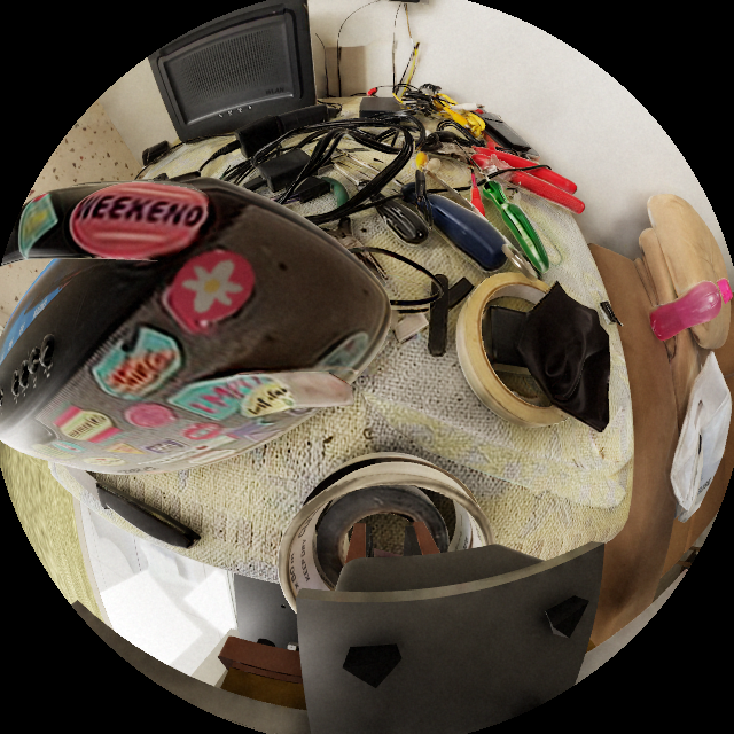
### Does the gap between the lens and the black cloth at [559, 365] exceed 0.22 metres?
nope

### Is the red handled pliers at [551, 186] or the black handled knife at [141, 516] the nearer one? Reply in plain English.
Of the red handled pliers at [551, 186] and the black handled knife at [141, 516], the shallower in depth is the black handled knife.

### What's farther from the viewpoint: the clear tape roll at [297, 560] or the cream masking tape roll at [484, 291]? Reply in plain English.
Between the clear tape roll at [297, 560] and the cream masking tape roll at [484, 291], the more distant from the lens is the cream masking tape roll.

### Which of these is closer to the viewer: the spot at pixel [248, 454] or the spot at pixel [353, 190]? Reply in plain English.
Checking the spot at pixel [248, 454] against the spot at pixel [353, 190], the one with less depth is the spot at pixel [248, 454].

